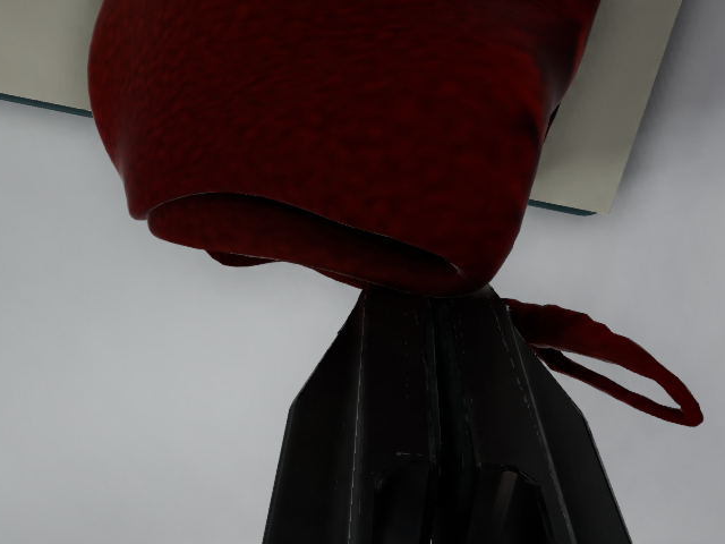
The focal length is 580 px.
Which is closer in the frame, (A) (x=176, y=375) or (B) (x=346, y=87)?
(B) (x=346, y=87)

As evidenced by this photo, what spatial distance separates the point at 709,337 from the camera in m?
0.143

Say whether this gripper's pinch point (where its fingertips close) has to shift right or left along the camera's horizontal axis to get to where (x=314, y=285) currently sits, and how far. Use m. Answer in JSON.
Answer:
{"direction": "left", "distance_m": 0.022}

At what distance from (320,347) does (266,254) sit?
75 millimetres

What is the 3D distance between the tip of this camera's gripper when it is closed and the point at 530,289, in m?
0.050

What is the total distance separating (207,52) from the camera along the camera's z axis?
82mm

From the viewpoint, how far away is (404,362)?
6.2 cm

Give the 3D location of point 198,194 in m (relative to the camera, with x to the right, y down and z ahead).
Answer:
(-0.024, -0.011, 0.085)

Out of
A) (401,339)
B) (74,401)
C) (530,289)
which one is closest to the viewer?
(401,339)

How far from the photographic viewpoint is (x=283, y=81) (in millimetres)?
76

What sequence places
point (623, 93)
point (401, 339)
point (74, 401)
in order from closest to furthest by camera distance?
point (401, 339), point (623, 93), point (74, 401)

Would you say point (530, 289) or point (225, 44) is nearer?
point (225, 44)

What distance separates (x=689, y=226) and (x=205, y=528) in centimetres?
15.8

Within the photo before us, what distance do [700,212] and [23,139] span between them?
0.159m

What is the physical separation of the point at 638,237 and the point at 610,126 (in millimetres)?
32

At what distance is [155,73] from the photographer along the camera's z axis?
0.286 feet

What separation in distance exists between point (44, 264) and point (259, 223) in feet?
0.310

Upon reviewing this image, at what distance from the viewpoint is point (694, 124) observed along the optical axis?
12.6 cm

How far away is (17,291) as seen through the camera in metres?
0.151

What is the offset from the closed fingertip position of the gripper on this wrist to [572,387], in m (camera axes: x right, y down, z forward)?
(0.045, 0.030, 0.047)

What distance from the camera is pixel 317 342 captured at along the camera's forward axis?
5.94 inches

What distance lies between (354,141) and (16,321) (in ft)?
0.416

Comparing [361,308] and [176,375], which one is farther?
[176,375]

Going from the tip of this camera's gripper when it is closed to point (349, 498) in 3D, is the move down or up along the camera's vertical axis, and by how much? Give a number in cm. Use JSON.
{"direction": "down", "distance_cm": 2.1}

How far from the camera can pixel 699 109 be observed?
0.124m

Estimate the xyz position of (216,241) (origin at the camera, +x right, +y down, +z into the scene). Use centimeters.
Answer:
(-2.0, -0.4, 8.2)

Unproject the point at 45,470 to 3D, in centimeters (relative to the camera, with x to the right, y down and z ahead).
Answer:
(-9.2, 5.8, 17.2)
